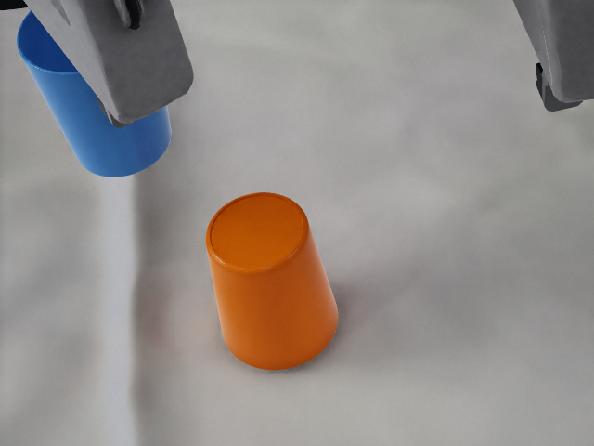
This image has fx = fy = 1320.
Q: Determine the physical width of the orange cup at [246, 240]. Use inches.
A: 2.3
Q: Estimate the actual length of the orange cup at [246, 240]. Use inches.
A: 3.8
